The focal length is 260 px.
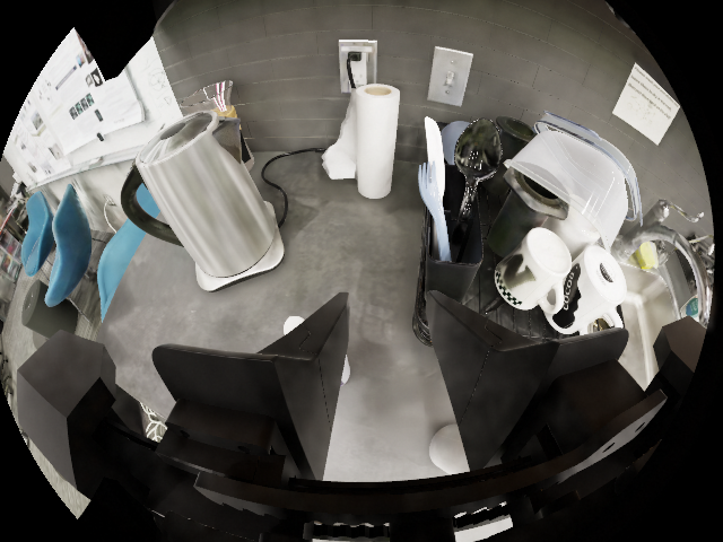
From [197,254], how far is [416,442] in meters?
0.394

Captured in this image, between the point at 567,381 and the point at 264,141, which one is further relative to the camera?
the point at 264,141

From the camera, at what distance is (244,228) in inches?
13.06

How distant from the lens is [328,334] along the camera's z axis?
70 millimetres

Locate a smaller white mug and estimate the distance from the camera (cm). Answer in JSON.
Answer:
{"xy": [520, 285], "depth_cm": 28.8}

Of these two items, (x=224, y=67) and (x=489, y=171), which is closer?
(x=489, y=171)

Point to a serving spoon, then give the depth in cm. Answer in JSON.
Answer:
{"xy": [478, 148], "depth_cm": 25.9}

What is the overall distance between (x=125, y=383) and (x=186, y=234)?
1.011 feet

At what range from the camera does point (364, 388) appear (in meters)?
0.314

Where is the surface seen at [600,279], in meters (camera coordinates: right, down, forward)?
(0.287, 0.010, 0.219)

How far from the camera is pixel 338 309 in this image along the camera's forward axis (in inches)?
3.45

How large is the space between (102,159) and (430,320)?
1694 mm

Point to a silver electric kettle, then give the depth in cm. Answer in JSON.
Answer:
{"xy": [197, 198], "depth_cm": 25.1}

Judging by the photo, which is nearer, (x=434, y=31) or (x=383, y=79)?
(x=434, y=31)

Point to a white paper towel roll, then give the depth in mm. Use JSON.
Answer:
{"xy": [372, 129], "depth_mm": 350}

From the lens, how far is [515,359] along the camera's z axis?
4.8 centimetres

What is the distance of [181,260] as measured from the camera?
41.8 cm

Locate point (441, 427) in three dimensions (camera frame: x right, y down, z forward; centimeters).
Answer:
(10.3, 20.3, 28.4)

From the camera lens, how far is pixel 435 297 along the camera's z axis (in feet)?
0.323

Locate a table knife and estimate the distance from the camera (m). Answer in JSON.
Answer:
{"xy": [435, 146], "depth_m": 0.250}

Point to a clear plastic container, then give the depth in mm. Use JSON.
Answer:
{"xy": [562, 153], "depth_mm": 222}

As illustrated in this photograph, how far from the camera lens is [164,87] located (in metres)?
0.520

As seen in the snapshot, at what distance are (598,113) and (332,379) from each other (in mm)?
626
